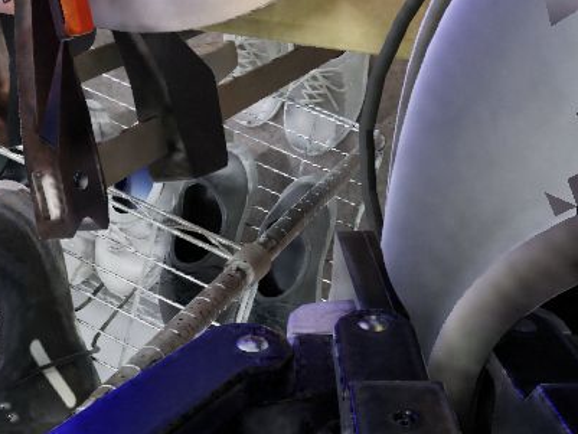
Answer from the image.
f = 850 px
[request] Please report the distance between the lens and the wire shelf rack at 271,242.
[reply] 28.4 in
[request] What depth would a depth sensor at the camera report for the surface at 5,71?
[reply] 15.4 in
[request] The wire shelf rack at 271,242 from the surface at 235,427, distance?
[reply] 23.8 in
